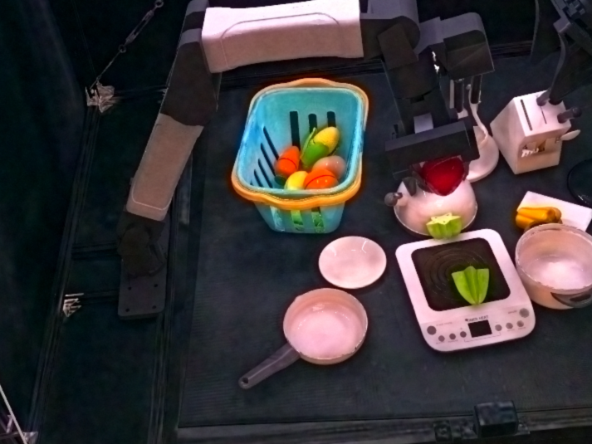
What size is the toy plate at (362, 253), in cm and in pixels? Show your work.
Real size ≈ 9.9 cm
Edge pixels: (318, 262), (386, 262)
Size in pixels = 386 - 318 = 68 px
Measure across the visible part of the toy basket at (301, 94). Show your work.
Real size ≈ 18.6 cm
Edge pixels: (240, 148), (361, 161)
Size in pixels = √((361 - 240)² + (161 - 148)²) = 122 px
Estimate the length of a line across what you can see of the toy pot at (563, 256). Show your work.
Real size ≈ 12.3 cm
Edge pixels: (545, 306), (570, 225)
Size in pixels = √((570 - 545)² + (306 - 225)²) = 85 px
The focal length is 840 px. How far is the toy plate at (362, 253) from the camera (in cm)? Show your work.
Depth = focal length × real size / size in pixels = 840 × 9.9 / 68 = 122.3 cm
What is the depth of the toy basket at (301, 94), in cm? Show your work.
Depth = focal length × real size / size in pixels = 840 × 18.6 / 122 = 128.1 cm
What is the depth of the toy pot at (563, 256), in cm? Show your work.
Depth = focal length × real size / size in pixels = 840 × 12.3 / 85 = 121.6 cm
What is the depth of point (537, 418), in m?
1.040
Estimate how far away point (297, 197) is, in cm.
120.1
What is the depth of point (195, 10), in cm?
98.1
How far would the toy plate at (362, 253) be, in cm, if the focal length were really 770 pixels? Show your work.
Depth = focal length × real size / size in pixels = 770 × 9.9 / 68 = 112.1 cm
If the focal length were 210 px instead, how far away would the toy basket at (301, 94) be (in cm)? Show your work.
Depth = focal length × real size / size in pixels = 210 × 18.6 / 122 = 32.0 cm
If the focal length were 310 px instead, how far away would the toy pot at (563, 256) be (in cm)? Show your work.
Depth = focal length × real size / size in pixels = 310 × 12.3 / 85 = 44.9 cm
